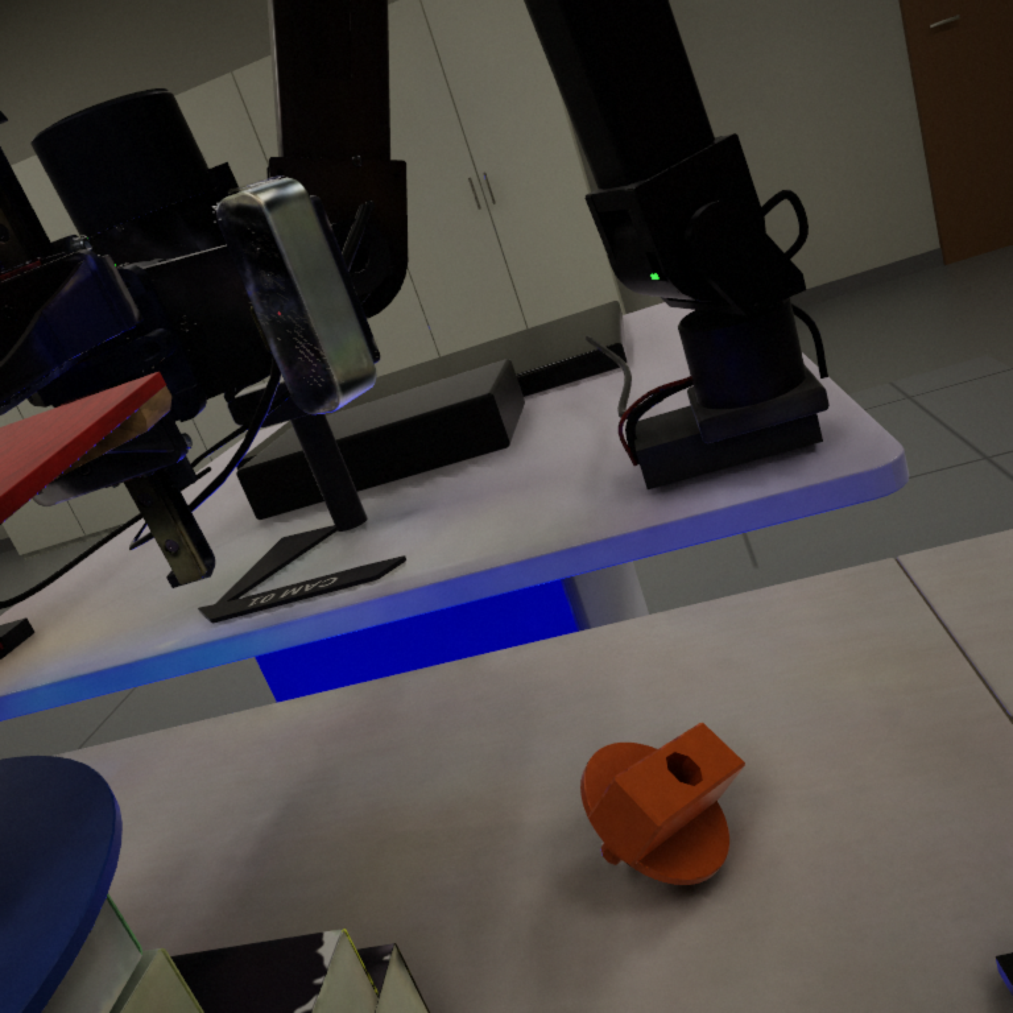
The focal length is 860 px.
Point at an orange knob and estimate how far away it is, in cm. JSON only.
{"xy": [620, 794], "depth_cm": 20.8}
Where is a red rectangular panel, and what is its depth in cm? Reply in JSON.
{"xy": [69, 438], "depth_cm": 18.2}
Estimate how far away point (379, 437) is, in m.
0.70
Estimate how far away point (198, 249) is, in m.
0.36
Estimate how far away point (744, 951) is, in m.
0.20
